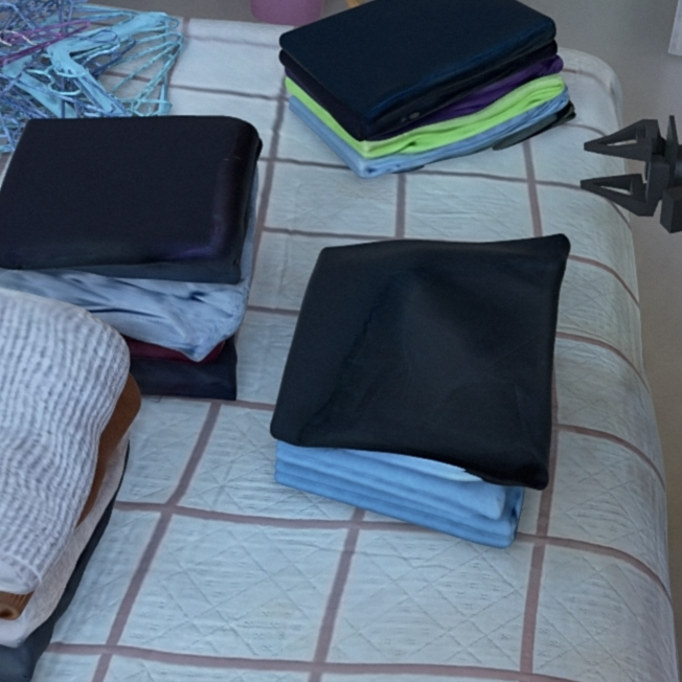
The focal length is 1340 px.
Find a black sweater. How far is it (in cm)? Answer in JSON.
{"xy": [461, 404], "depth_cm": 124.6}
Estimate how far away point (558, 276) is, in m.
1.404
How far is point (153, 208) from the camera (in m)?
1.332
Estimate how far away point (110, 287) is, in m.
1.311
